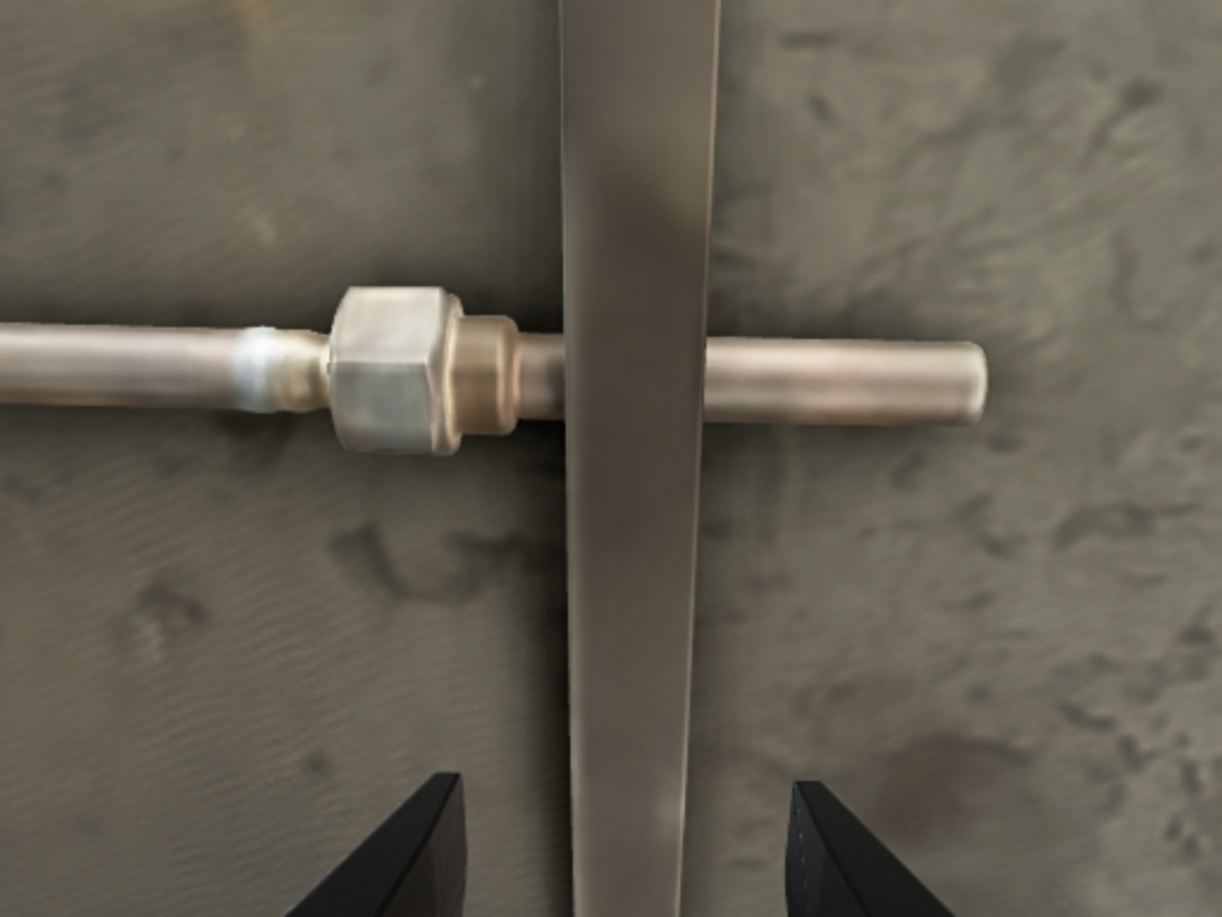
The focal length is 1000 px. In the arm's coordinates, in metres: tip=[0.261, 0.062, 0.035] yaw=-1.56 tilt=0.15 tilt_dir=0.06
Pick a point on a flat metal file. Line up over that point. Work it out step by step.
Flat metal file: at (619, 715)
Spot straight below the gripper: (631, 621)
Offset right in the picture ≈ -0.001 m
Offset up in the picture ≈ -0.019 m
Picture right, in the arm's axes = (cos(yaw), sin(yaw)) = (cos(-1.56), sin(-1.56)) = (0.011, -1.000)
Picture up, in the arm's axes = (-sin(yaw), cos(yaw)) = (1.000, 0.011)
Move = offset right × picture right + offset up × picture up = -0.001 × (0.011, -1.000) + (-0.019) × (1.000, 0.011) = (-0.019, 0.001) m
Goal = tip + move = (0.261, 0.062) + (-0.019, 0.001) = (0.242, 0.063) m
Length of the move = √((-0.019)² + 0.001²) = 0.019 m
Lined up before the move (within 0.02 m)? 0.019 < 0.02, so yes
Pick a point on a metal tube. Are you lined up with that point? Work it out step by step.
Metal tube: at (416, 395)
Spot straight below the gripper: (631, 621)
Offset right in the picture ≈ -0.032 m
Offset up in the picture ≈ 0.037 m
Picture right, in the arm's axes = (cos(yaw), sin(yaw)) = (cos(-1.56), sin(-1.56)) = (0.011, -1.000)
Picture up, in the arm's axes = (-sin(yaw), cos(yaw)) = (1.000, 0.011)
Move = offset right × picture right + offset up × picture up = -0.032 × (0.011, -1.000) + 0.037 × (1.000, 0.011) = (0.037, 0.032) m
Goal = tip + move = (0.261, 0.062) + (0.037, 0.032) = (0.298, 0.094) m
Length of the move = √(0.037² + 0.032²) = 0.049 m
Lined up (within 0.02 m)? 0.049 ≥ 0.02, so no
